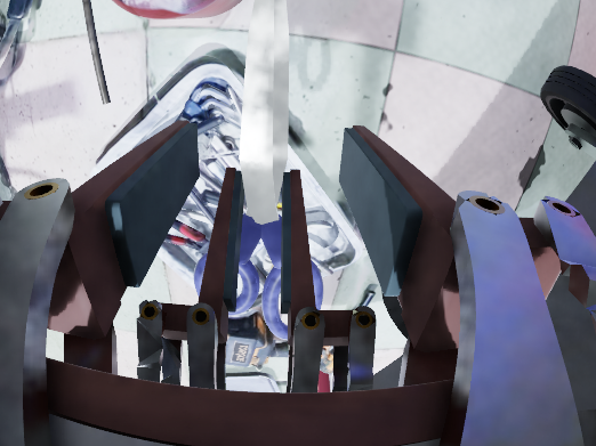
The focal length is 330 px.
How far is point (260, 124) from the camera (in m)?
0.132
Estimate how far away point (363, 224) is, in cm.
7.8
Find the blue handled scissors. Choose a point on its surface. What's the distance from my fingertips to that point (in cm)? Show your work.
Where the fingertips would meet: pixel (269, 149), depth ≈ 11.0 cm
Blue handled scissors: pixel (258, 87), depth ≈ 12.4 cm
Forward = object depth − fingertip depth = 12.4 − 11.0 = 1.4 cm
Right of the fingertips ≈ -0.5 cm
Down from the fingertips ≈ -2.8 cm
Straight-line distance = √(forward² + right² + down²) = √(1.4² + (-0.5)² + (-2.8)²) = 3.2 cm
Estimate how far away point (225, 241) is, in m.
0.124
